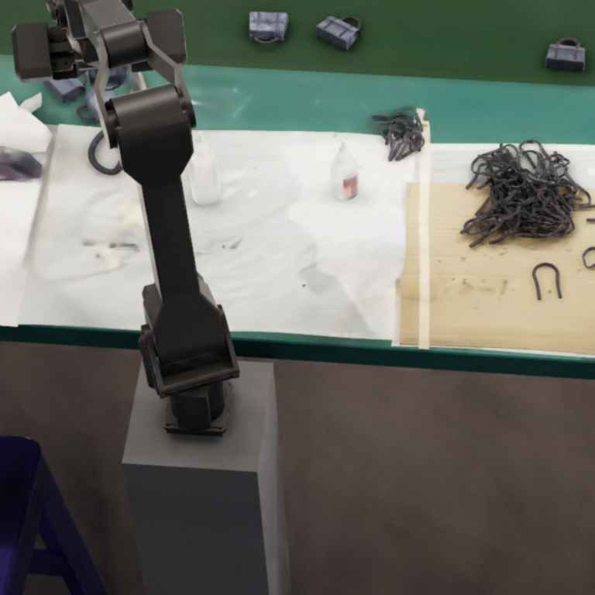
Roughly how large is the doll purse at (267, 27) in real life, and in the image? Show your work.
Actual size ≈ 4.5 cm
Edge pixels: (249, 27), (286, 27)
Apparent size = 286 - 249 = 37 px
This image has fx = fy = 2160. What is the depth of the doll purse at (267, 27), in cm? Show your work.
Depth = focal length · actual size / apparent size = 2160 · 4.5 / 37 = 262.7 cm
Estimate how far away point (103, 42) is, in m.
2.013
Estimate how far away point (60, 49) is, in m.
2.353
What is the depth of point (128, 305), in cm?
234.0
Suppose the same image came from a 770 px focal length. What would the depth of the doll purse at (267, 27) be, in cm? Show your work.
Depth = focal length · actual size / apparent size = 770 · 4.5 / 37 = 93.6 cm
